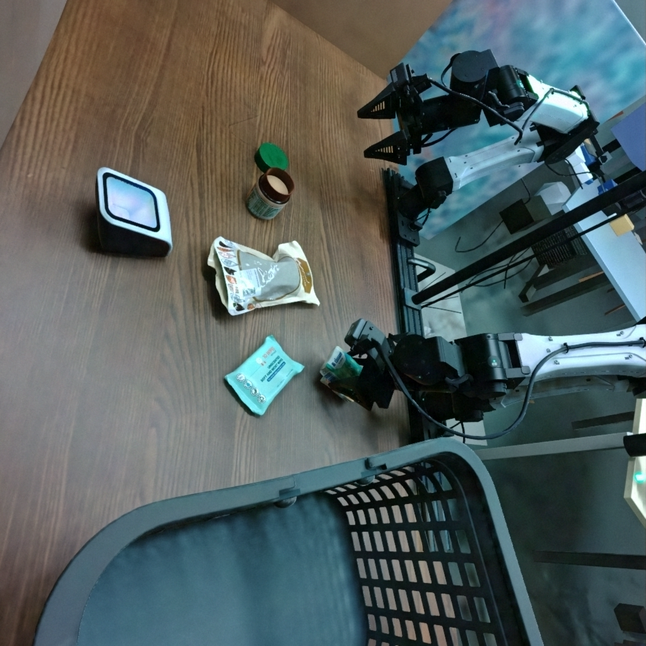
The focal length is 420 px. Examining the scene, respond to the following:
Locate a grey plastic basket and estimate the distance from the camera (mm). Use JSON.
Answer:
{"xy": [159, 594], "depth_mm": 473}

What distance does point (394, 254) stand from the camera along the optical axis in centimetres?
100.8

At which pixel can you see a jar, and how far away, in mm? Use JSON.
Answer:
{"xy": [274, 190], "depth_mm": 741}

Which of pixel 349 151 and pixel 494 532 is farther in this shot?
pixel 349 151

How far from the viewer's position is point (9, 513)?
0.447 meters

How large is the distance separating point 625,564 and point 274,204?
205.1 centimetres

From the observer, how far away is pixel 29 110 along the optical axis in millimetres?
621

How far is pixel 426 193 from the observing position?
932 mm

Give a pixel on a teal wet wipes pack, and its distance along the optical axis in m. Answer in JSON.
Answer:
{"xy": [252, 384], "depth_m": 0.644}

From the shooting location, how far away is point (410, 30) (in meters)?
1.187

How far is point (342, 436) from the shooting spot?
0.733 meters

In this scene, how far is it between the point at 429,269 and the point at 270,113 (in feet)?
1.693

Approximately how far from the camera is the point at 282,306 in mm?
760

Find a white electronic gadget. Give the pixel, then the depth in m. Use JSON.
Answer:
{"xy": [118, 214], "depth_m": 0.595}

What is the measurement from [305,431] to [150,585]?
11.79 inches

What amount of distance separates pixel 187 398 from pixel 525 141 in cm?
85.2

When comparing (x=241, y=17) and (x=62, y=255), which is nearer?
(x=62, y=255)

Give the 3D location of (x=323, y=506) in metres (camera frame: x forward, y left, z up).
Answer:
(0.631, 0.000, -0.278)

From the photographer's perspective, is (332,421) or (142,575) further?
(332,421)

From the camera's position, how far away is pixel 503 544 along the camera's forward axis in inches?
17.94

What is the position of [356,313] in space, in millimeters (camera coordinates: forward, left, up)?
(864, -69, 20)
